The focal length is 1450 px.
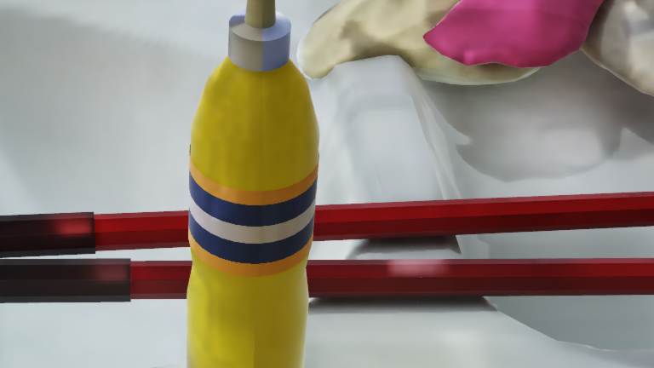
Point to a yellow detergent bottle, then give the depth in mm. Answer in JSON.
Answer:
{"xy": [231, 201], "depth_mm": 675}

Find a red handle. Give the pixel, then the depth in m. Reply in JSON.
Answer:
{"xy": [367, 276], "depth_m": 0.836}

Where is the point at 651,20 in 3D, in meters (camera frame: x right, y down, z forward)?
(0.245, -0.123, 1.097)

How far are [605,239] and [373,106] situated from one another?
20.5cm

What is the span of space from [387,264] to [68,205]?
1.353ft

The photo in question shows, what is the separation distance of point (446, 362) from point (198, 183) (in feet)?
0.684

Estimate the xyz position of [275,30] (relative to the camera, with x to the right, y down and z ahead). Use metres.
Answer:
(-0.023, -0.068, 0.645)

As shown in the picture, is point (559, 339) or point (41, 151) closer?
point (559, 339)

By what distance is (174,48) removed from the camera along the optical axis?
1137 mm

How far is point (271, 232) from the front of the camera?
0.686 metres

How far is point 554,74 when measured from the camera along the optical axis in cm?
114.3

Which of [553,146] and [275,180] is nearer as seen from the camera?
[275,180]

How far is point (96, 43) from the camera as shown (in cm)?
114.0

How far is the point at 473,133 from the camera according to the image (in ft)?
3.613

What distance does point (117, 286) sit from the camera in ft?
2.689

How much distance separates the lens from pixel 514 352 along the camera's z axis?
0.824 metres

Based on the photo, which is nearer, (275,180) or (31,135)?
(275,180)

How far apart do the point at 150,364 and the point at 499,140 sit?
313 mm

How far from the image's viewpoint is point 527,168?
1.089 meters
